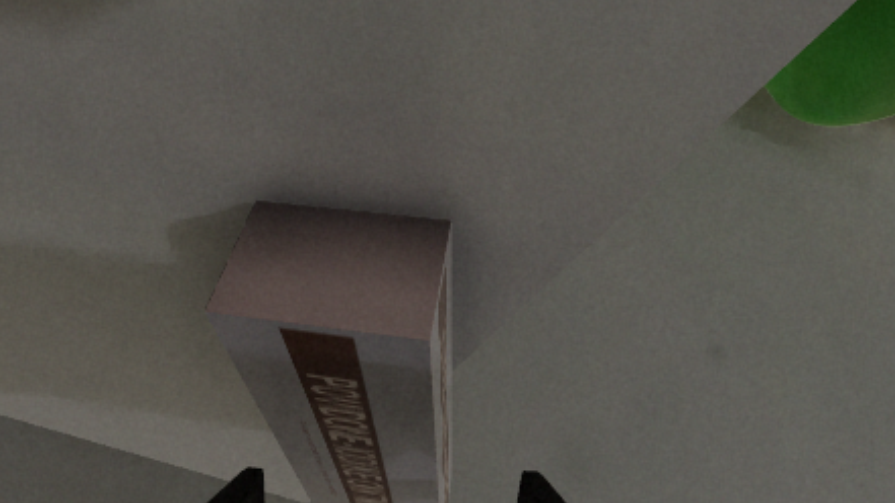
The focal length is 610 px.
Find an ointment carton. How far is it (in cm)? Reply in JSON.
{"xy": [354, 315], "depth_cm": 7.9}
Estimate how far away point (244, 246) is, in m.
0.088
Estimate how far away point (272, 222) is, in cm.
9.0
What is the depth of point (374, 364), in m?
0.084
